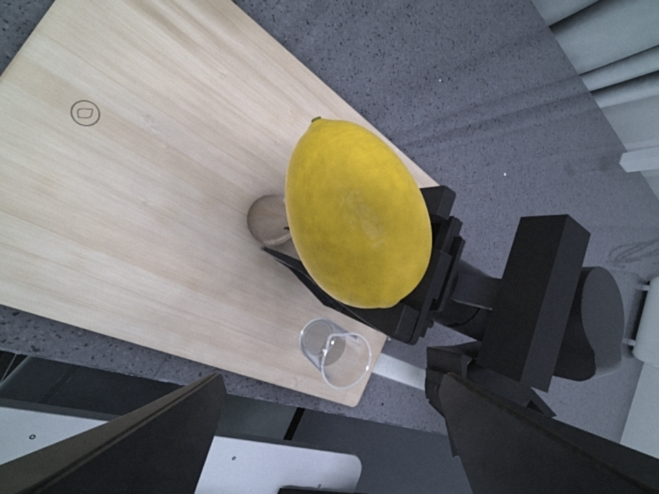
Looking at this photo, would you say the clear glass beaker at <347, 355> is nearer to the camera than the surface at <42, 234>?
No

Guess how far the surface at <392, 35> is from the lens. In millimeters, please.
346 millimeters

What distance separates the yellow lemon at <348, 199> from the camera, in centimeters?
11.9 centimeters

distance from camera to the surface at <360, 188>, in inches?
4.7 inches

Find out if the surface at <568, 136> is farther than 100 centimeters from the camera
No

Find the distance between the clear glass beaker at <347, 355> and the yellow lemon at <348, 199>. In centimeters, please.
21.3 centimeters

